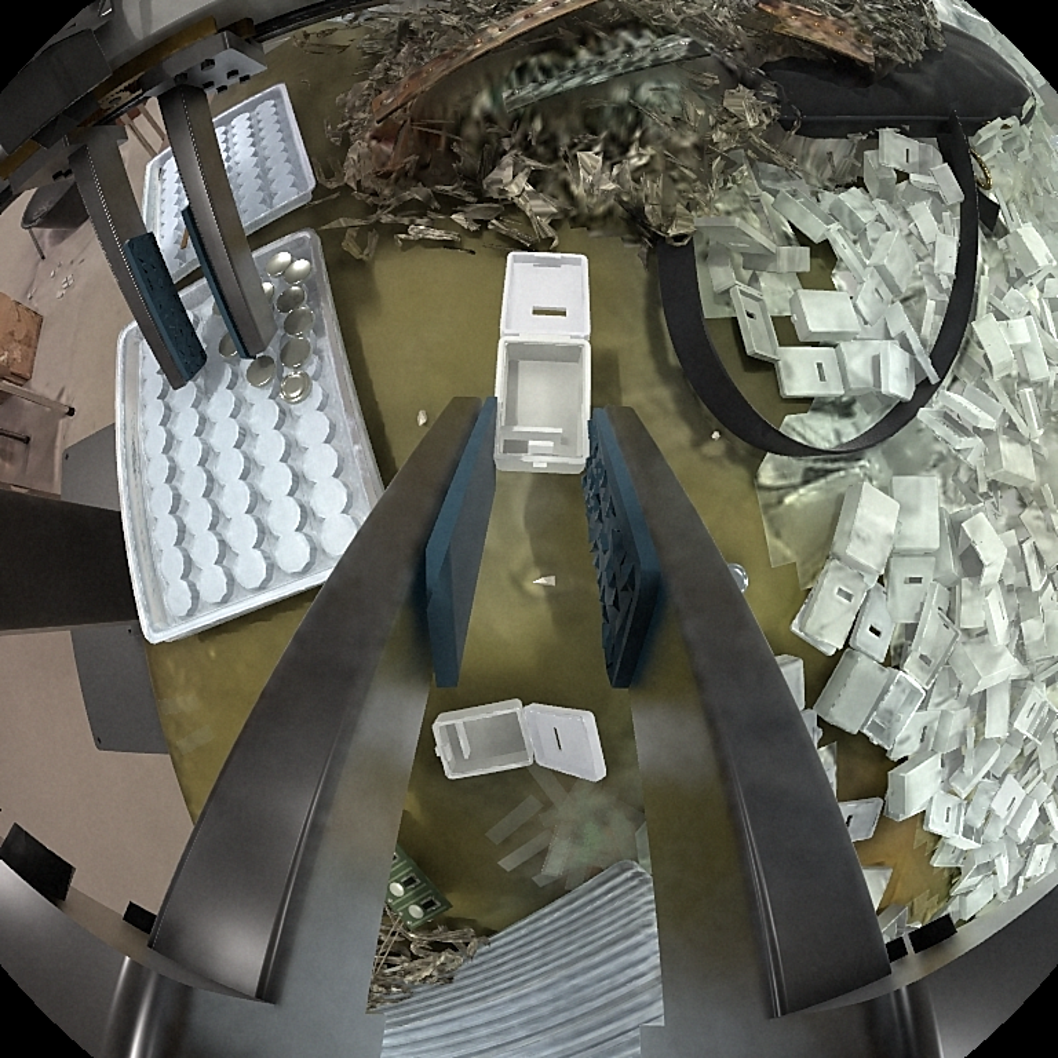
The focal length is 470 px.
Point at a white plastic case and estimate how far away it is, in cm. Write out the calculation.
Location: (536, 390)
Edge pixels: (497, 361), (590, 363)
Apparent size = √((590 - 497)² + (363 - 361)²) = 93 px
Physical size ≈ 1.9 cm
Distance = focal length · physical size / apparent size = 470 · 1.9 / 93 = 9.6 cm
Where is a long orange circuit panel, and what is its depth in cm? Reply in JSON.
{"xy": [452, 90], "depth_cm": 11.7}
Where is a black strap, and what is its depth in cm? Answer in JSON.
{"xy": [695, 350], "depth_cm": 13.3}
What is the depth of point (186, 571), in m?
0.128
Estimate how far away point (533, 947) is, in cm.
11.0
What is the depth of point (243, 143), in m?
0.156
